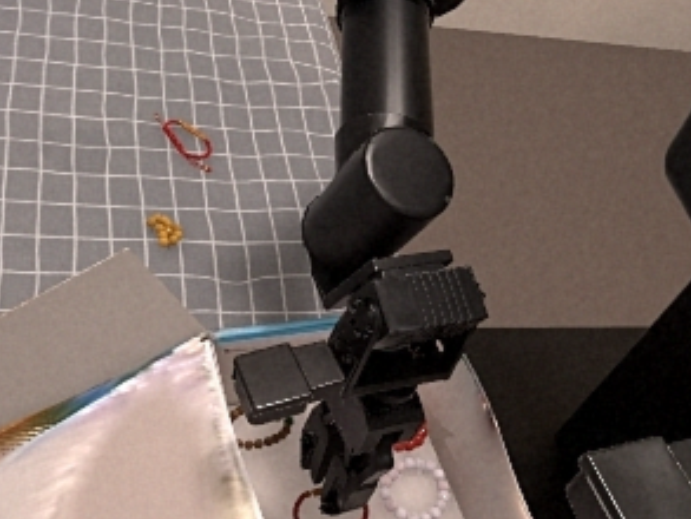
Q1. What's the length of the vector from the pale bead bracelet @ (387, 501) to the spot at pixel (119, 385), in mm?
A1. 274 mm

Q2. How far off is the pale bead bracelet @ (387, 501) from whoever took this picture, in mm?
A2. 778 mm

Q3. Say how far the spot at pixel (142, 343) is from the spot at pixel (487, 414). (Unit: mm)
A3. 319 mm

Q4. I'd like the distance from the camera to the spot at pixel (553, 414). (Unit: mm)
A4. 1296 mm

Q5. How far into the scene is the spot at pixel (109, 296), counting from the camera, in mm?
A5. 663 mm

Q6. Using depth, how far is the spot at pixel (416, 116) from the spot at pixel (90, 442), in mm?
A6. 388 mm

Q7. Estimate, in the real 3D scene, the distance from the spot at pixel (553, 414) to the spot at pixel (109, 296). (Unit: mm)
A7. 844 mm

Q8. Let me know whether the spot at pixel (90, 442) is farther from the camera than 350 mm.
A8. yes

